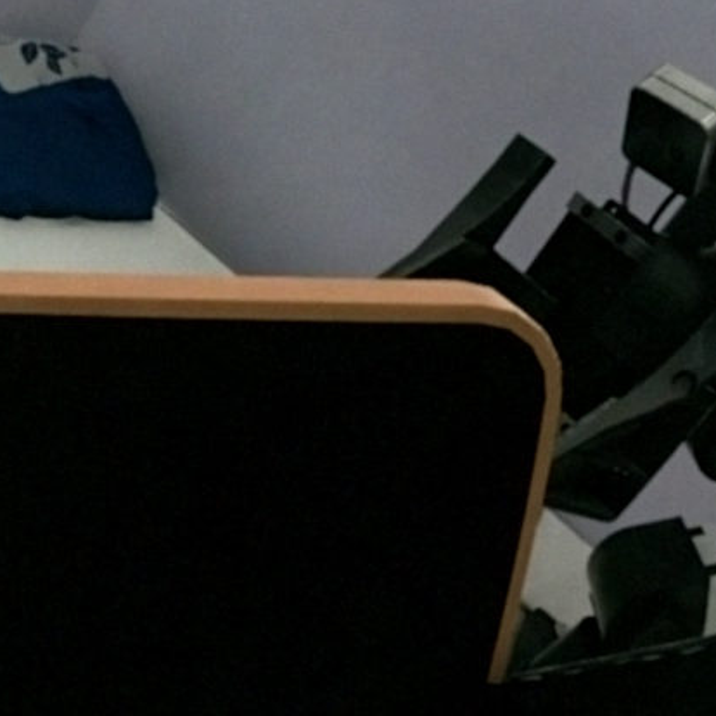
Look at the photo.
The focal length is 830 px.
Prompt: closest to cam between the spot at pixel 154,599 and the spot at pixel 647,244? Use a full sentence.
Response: Of the spot at pixel 154,599 and the spot at pixel 647,244, the one in front from the camera's view is the spot at pixel 154,599.

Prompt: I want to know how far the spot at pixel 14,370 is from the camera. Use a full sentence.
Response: The z-distance from the camera to the spot at pixel 14,370 is 2.9 in.

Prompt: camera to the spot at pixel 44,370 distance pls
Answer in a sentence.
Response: The distance from the camera to the spot at pixel 44,370 comes out to 2.9 in.

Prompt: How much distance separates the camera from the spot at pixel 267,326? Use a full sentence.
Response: The scene depth at the spot at pixel 267,326 is 3.0 in.

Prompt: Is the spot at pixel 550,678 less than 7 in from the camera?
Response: yes

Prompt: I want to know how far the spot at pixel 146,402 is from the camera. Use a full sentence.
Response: The spot at pixel 146,402 has a depth from the camera of 3.1 in.

